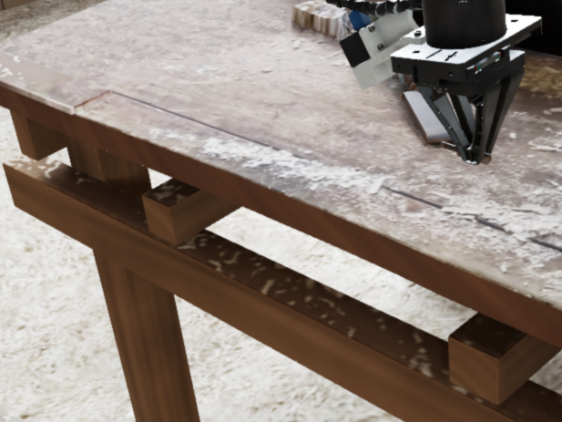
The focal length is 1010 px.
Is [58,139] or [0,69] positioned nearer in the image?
[0,69]

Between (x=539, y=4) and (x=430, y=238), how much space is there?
36.4cm

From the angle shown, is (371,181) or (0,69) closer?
(371,181)

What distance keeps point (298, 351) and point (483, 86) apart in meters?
0.376

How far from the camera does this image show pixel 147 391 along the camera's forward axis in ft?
4.706

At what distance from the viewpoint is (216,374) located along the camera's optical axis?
5.842 ft

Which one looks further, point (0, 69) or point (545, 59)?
point (0, 69)

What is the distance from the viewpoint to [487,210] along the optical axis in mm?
801

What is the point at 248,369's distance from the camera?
1.759 m

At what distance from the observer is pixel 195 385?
1760 millimetres

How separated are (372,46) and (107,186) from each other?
20.68 inches

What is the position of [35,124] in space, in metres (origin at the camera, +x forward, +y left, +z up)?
(1.236, 0.303, 0.107)

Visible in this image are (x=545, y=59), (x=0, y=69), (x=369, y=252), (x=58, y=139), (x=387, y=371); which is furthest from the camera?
(x=58, y=139)

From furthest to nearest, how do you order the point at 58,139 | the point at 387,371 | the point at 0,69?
1. the point at 58,139
2. the point at 0,69
3. the point at 387,371

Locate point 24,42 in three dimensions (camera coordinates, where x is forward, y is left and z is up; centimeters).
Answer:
(127.0, 32.6, 21.4)

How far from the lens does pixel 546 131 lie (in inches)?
35.41

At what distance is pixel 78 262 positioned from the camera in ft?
7.466

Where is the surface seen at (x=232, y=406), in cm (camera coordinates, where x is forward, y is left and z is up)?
(165.6, 8.0, -32.3)

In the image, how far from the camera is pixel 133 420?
5.550 feet

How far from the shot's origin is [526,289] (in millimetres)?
707

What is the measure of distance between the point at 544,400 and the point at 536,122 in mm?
247

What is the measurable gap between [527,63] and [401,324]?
299 millimetres

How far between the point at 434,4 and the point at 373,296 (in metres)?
1.178
